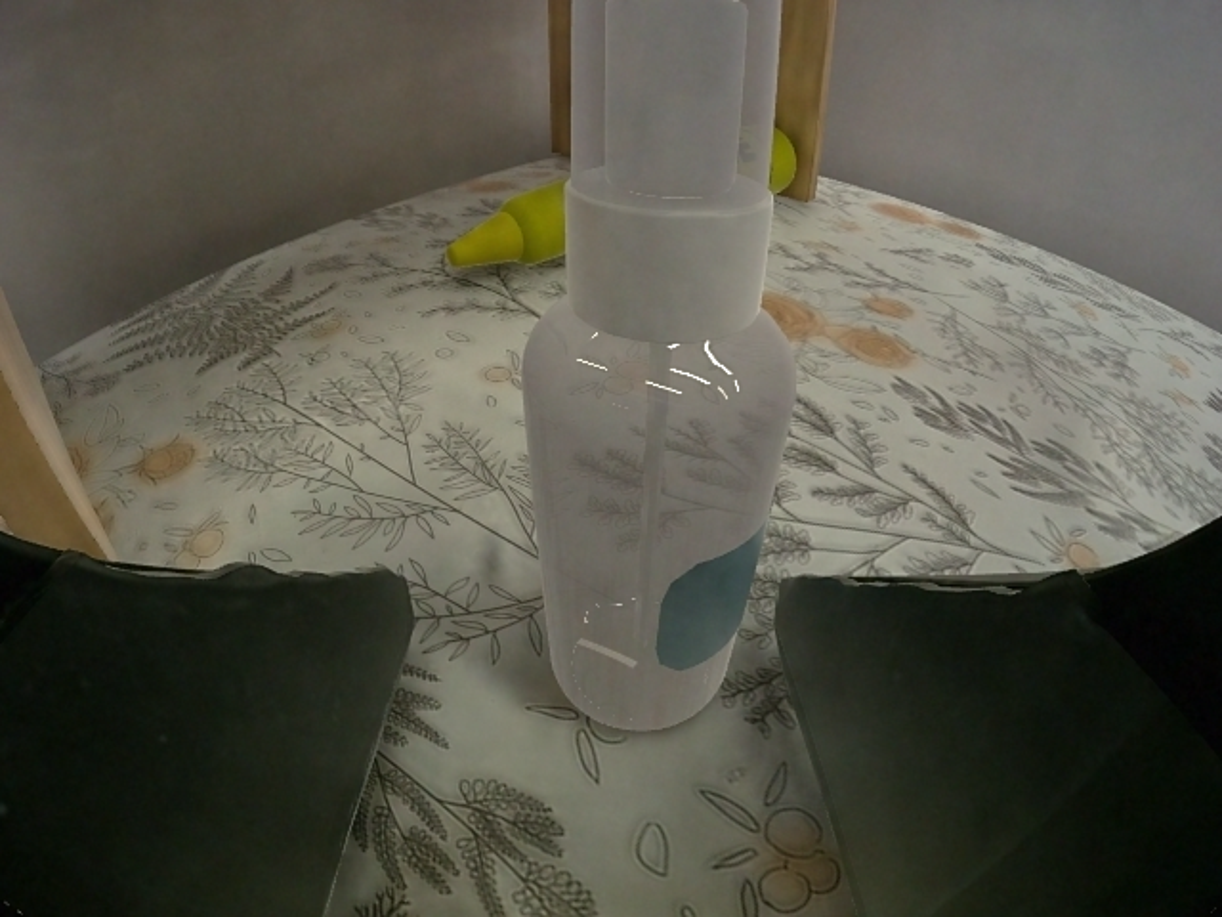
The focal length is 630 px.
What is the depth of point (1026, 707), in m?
0.038
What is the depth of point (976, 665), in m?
0.045
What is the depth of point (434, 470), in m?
0.153
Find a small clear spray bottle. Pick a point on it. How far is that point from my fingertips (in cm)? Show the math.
Where the fingertips would meet: pixel (596, 545), depth: about 10.0 cm
Small clear spray bottle: pixel (638, 505), depth: about 6.4 cm
Ahead = object depth - fingertip depth = 6.4 - 10.0 = -3.6 cm
Right of the fingertips: about 0.5 cm
Down from the fingertips: about -0.9 cm
Distance = sqrt(ahead^2 + right^2 + down^2) = sqrt((-3.6)^2 + 0.5^2 + (-0.9)^2) = 3.7 cm
